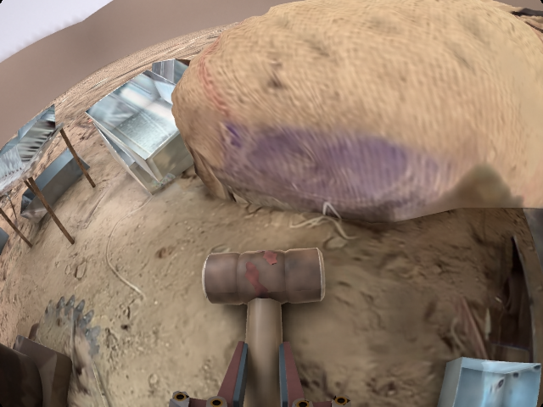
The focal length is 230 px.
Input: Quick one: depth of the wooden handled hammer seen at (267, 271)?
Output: 16.3 cm
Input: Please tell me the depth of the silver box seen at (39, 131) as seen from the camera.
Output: 20.8 cm
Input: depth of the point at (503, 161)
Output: 10.1 cm
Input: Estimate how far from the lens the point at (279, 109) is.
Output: 14.3 cm
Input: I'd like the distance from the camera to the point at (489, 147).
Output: 9.3 cm
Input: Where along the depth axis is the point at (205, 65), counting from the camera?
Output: 12.9 cm
